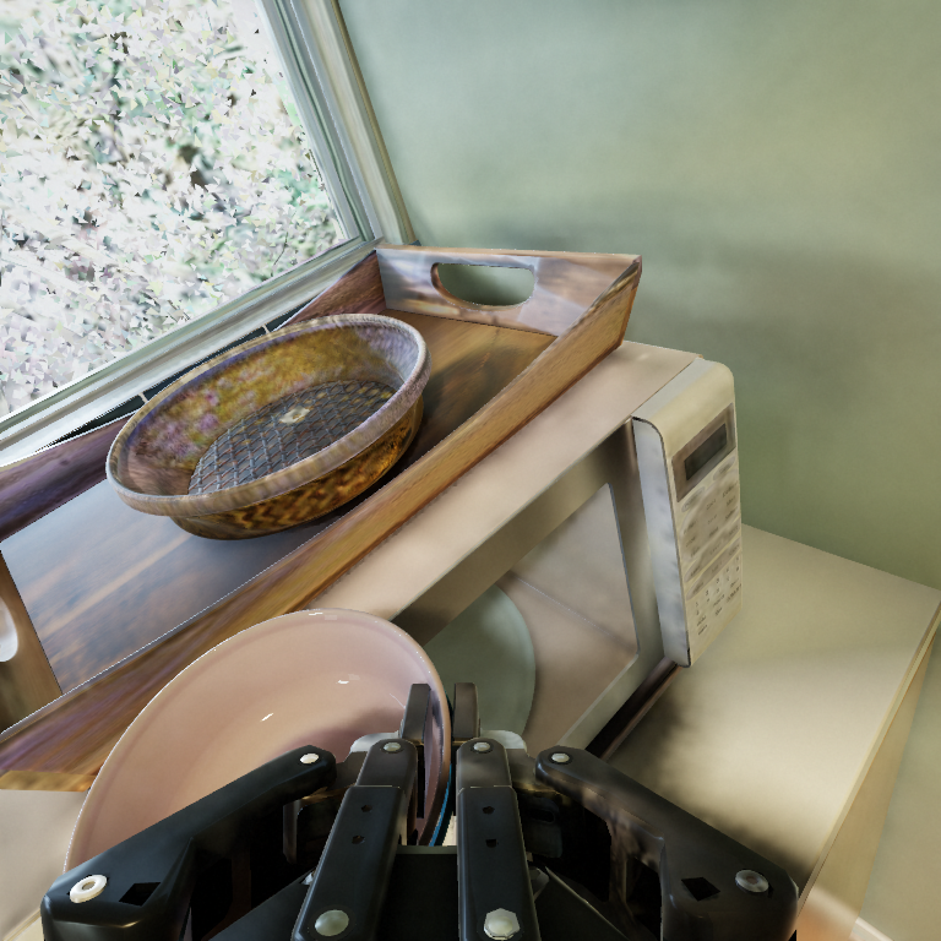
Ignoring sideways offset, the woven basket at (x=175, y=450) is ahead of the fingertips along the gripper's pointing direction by 324 mm.
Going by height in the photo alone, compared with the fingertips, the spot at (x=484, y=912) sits lower.
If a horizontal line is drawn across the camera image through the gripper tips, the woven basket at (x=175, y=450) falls above it.
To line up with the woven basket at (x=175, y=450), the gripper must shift left.
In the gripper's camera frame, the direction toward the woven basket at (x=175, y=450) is up.
